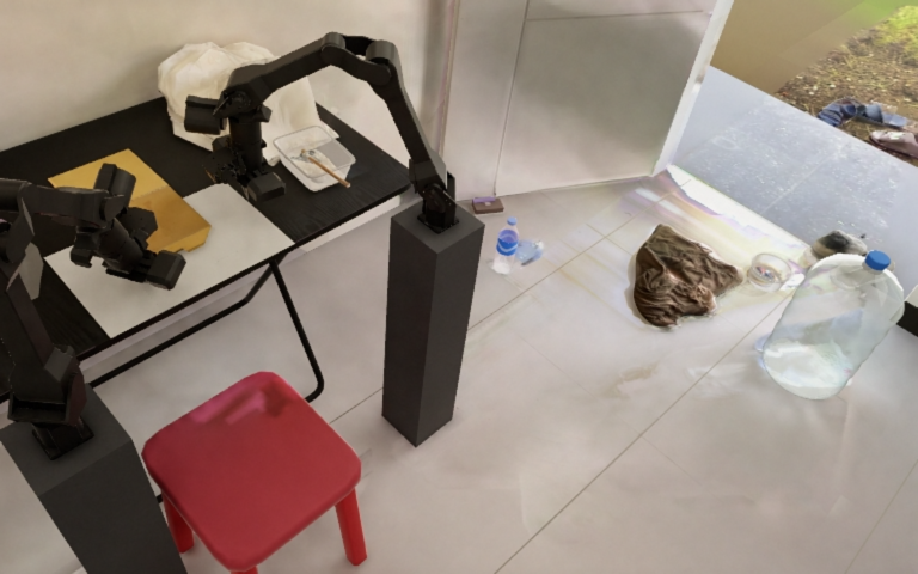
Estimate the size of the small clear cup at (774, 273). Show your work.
Physical span: about 14.6 cm
Endpoints: (750, 265), (792, 279)
Span in the image = sqrt((792 - 750)^2 + (279 - 265)^2) = 44 px
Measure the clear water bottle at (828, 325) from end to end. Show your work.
Physical span: about 50.3 cm
Endpoints: (779, 386), (886, 254)
Span in the image = sqrt((886 - 779)^2 + (386 - 254)^2) = 170 px
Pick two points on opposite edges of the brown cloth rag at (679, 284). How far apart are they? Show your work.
Physical span: about 33.2 cm
Endpoints: (637, 254), (715, 310)
Span in the image = sqrt((715 - 637)^2 + (310 - 254)^2) = 96 px
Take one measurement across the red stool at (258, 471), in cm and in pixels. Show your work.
Physical span: about 38.9 cm
Endpoints: (154, 480), (362, 463)
Span in the image = sqrt((362 - 154)^2 + (480 - 463)^2) = 209 px
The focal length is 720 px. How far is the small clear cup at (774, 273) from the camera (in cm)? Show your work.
Depth = focal length * physical span / span in the image = 720 * 14.6 / 44 = 238.9 cm
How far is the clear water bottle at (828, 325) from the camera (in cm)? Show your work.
Depth = focal length * physical span / span in the image = 720 * 50.3 / 170 = 213.0 cm
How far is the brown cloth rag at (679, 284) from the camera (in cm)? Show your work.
Depth = focal length * physical span / span in the image = 720 * 33.2 / 96 = 249.0 cm
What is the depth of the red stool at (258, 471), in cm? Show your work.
Depth = focal length * physical span / span in the image = 720 * 38.9 / 209 = 134.0 cm
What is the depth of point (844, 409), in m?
2.208
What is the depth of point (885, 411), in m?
2.218
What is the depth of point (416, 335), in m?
1.651
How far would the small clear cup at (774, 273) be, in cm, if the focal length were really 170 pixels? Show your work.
Depth = focal length * physical span / span in the image = 170 * 14.6 / 44 = 56.4 cm
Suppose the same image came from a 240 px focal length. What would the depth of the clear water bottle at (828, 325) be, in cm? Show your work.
Depth = focal length * physical span / span in the image = 240 * 50.3 / 170 = 71.0 cm
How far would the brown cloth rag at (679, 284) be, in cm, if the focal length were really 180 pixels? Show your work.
Depth = focal length * physical span / span in the image = 180 * 33.2 / 96 = 62.3 cm
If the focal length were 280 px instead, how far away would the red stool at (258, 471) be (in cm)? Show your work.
Depth = focal length * physical span / span in the image = 280 * 38.9 / 209 = 52.1 cm
